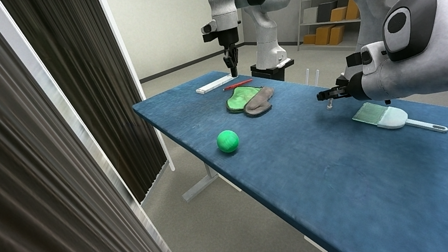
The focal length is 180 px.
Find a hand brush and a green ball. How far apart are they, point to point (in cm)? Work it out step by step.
Hand brush: pixel (398, 119), depth ≈ 51.7 cm
Green ball: pixel (231, 139), depth ≈ 49.6 cm
Difference in the image plane ≈ 47.8 cm
Depth difference = 51.7 − 49.6 = 2.1 cm
Straight-line distance = √(difference in the image plane² + depth difference²) = √(47.8² + 2.1²) = 47.8 cm
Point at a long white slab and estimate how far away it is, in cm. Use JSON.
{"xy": [218, 82], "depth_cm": 100.6}
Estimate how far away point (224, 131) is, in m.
0.514
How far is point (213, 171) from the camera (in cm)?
134.9
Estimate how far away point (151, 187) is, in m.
1.252
